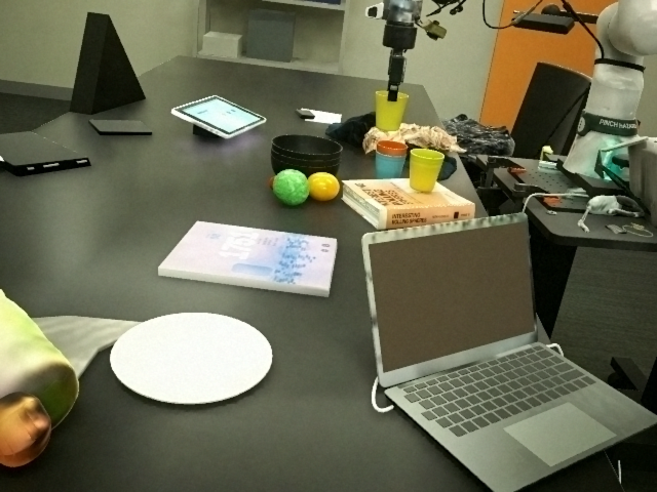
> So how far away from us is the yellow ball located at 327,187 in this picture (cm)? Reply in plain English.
I'd estimate 149cm.
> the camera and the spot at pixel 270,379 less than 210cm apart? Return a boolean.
True
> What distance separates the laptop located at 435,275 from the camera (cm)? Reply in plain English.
I'd say 90cm.
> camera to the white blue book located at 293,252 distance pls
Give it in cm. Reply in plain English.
120cm.
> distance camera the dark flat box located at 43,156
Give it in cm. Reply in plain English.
That's 152cm.
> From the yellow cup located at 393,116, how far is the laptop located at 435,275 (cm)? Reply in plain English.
About 75cm, straight-line.
